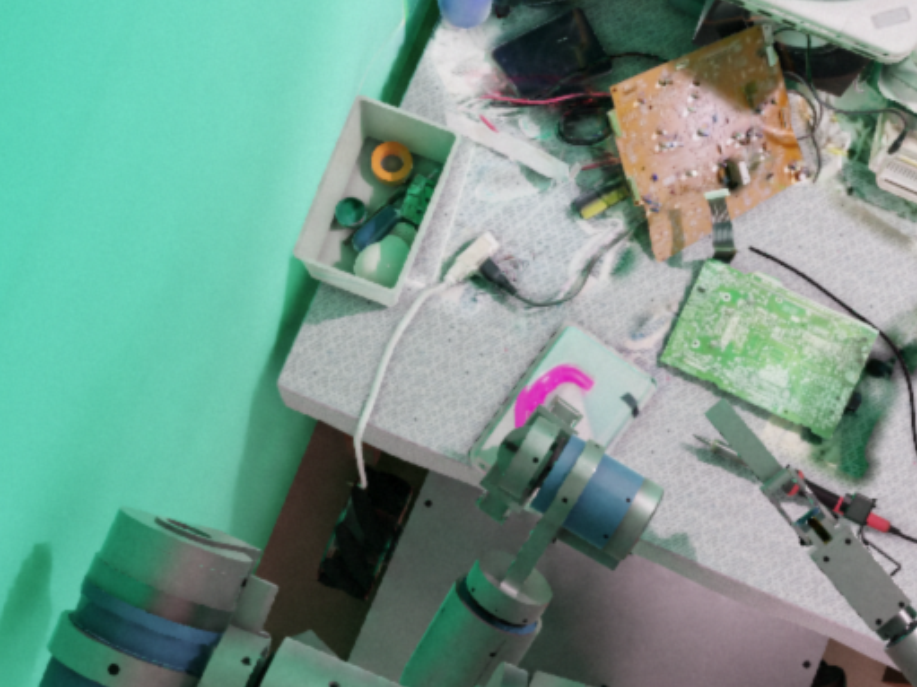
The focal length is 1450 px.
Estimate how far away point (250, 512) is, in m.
1.794
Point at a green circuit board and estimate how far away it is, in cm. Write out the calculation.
Pixel: (707, 341)
Endpoints: (698, 277), (868, 356)
Apparent size = √((868 − 698)² + (356 − 277)²) = 187 px
True size ≈ 18.4 cm
Depth = focal length × true size / apparent size = 1450 × 18.4 / 187 = 142.7 cm
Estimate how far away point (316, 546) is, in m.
2.132
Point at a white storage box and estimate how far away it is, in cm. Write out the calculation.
Pixel: (314, 232)
Endpoints: (340, 288), (409, 113)
Apparent size = √((409 − 340)² + (288 − 113)²) = 188 px
True size ≈ 17.9 cm
Depth = focal length × true size / apparent size = 1450 × 17.9 / 188 = 138.1 cm
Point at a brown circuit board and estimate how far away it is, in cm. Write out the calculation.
Pixel: (682, 128)
Endpoints: (626, 176), (791, 110)
Apparent size = √((791 − 626)² + (176 − 110)²) = 178 px
True size ≈ 18.0 cm
Depth = focal length × true size / apparent size = 1450 × 18.0 / 178 = 146.6 cm
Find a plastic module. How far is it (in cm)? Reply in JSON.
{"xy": [912, 174], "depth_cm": 141.2}
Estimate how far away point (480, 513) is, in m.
1.839
